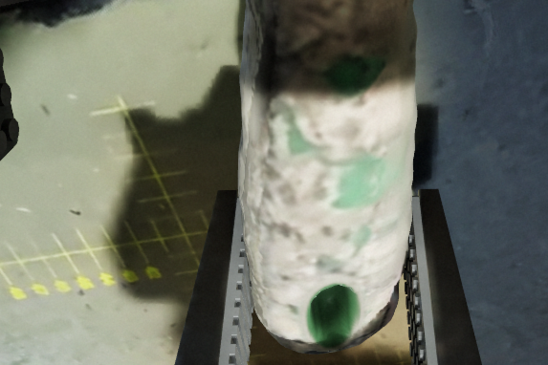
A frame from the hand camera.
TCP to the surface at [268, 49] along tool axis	1.3 centimeters
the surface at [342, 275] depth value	14.7 centimeters
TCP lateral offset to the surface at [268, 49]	left 0.8 centimeters
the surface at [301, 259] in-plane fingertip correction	left 0.3 centimeters and down 5.2 centimeters
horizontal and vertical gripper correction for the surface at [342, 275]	right 0.6 centimeters and down 5.8 centimeters
